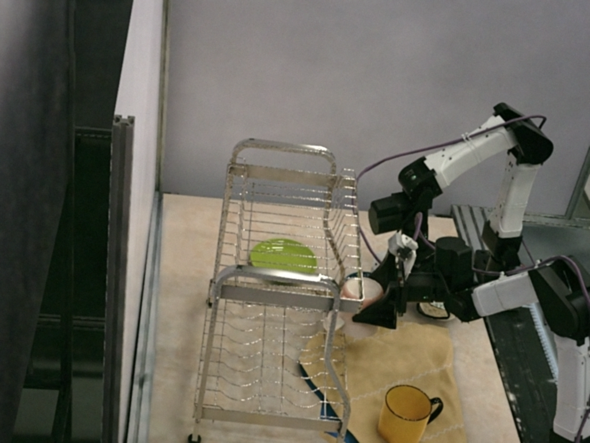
In the actual world, the yellow mug at (408, 420) is how far from the silver dish rack at (250, 295)? (in metres)
Answer:
about 0.41m
What is the depth separation between the yellow mug at (408, 420) and pixel (65, 134), the farther of the two? (in metres)
Answer:
about 0.48m
At what distance from the camera does pixel (484, 145) appear? (in metres)
Answer:
about 2.07m
Where along the depth axis is the silver dish rack at (250, 295), counting from the camera? (in metres)
Answer:
about 1.67m
Find the distance between pixel (422, 50) and the camera. (in metres)
Answer:
about 2.36m
In terms of depth, which comes first from the camera: pixel (254, 297) or pixel (231, 38)?
Answer:
pixel (254, 297)
How far does the camera sit from pixel (235, 61)? (in metres)
Answer:
about 2.35m
Distance between pixel (65, 134) and pixel (484, 145) please
(in metres)
Answer:
about 0.94m
